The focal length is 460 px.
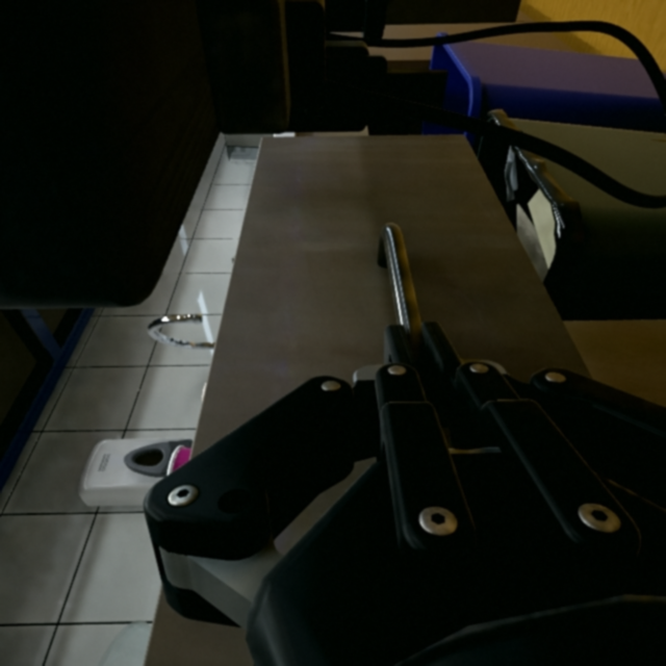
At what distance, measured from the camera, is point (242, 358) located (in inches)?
7.74

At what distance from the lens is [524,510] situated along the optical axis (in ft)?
0.266

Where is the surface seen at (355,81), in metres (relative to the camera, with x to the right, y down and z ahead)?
(0.011, -0.120, 0.218)

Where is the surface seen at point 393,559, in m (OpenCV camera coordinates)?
(0.010, 0.036, 0.073)

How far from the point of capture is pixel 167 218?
9.7 cm

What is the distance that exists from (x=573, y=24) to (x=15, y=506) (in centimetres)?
120.4

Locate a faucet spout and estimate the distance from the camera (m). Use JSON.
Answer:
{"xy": [177, 318], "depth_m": 0.990}

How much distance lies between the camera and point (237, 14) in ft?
0.399

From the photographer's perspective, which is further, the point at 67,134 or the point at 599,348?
the point at 599,348

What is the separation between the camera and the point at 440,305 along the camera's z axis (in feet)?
0.720

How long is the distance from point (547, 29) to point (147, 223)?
29.7 centimetres

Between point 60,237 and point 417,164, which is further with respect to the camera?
point 417,164

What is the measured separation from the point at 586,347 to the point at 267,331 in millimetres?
401

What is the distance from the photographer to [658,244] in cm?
54.4

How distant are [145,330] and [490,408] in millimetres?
1362

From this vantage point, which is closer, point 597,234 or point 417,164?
point 417,164

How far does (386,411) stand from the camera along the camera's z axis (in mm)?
101

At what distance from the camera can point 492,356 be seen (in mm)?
196
